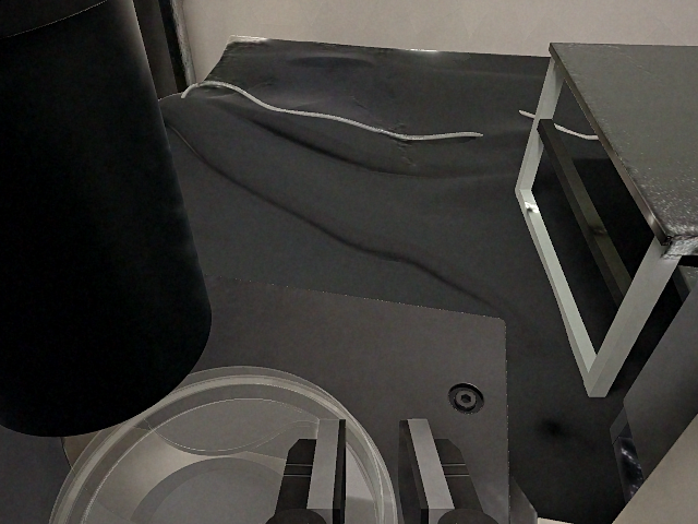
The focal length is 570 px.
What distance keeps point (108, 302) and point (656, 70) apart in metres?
0.493

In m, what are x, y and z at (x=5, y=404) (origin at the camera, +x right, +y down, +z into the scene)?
(-0.055, 0.023, 0.091)

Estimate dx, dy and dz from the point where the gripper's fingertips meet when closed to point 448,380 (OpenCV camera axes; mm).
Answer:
(29, -10, 56)

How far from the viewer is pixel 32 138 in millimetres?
63

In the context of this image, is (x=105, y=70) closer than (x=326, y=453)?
Yes

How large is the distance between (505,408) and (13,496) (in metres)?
0.156

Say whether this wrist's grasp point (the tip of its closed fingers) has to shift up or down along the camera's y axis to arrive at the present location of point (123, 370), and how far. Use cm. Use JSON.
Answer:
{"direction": "up", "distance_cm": 3.4}

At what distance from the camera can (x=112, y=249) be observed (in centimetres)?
7.9

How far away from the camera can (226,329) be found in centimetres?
21.7

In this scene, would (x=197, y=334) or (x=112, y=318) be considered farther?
(x=197, y=334)

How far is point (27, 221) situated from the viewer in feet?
0.224

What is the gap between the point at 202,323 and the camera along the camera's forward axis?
4.24 inches

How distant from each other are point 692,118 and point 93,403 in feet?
1.422

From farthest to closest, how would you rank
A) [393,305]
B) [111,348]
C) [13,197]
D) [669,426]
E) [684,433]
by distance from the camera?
[393,305] > [669,426] > [684,433] > [111,348] > [13,197]

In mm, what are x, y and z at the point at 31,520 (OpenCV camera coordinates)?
(-93, 75, 166)

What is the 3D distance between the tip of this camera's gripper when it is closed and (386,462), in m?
0.037

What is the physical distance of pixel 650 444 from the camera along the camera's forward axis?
0.200 meters

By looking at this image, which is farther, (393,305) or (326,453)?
(393,305)

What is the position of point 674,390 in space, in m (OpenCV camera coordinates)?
(0.106, 0.042, 0.185)

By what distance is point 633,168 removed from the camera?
0.350 meters

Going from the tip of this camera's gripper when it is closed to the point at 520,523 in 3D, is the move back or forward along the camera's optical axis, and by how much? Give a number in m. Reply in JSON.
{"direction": "forward", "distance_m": 0.034}

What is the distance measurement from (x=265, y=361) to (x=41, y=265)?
13.8 centimetres

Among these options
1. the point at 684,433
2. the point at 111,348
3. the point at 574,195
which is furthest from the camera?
the point at 574,195

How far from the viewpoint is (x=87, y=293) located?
7.9 cm

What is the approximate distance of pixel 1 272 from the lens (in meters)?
0.071
